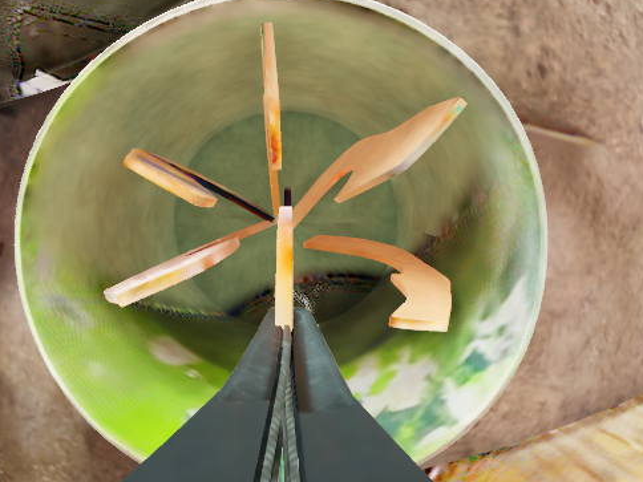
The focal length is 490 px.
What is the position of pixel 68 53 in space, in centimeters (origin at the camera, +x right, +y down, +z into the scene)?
(-16.4, -12.1, 27.4)

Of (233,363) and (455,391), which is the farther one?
(233,363)

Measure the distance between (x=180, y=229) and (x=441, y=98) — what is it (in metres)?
0.195

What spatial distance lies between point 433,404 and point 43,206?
14.1 cm

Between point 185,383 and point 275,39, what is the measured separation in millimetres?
138

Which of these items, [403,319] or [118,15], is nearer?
[403,319]

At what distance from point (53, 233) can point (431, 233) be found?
0.168 meters

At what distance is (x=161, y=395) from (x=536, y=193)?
14.5cm

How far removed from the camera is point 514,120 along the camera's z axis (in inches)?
5.10

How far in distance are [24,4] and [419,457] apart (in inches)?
11.64

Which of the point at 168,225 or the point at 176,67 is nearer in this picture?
the point at 176,67

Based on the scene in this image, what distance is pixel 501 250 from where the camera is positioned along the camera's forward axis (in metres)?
0.158

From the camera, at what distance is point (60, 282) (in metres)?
0.147

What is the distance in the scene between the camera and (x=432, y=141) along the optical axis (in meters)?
0.147

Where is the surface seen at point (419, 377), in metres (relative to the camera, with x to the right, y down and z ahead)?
(0.037, 0.052, 0.180)

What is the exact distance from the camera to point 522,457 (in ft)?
0.986

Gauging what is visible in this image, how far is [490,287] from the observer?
164mm

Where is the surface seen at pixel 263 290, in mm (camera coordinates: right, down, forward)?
(-36, 31, 305)

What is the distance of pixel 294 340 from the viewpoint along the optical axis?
0.275ft

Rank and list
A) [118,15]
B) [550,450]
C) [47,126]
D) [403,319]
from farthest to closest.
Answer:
1. [550,450]
2. [118,15]
3. [403,319]
4. [47,126]

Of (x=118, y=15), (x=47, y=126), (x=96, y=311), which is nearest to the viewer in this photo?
(x=47, y=126)

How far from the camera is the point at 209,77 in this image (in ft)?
0.604

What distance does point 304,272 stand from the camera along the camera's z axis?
30.5 centimetres
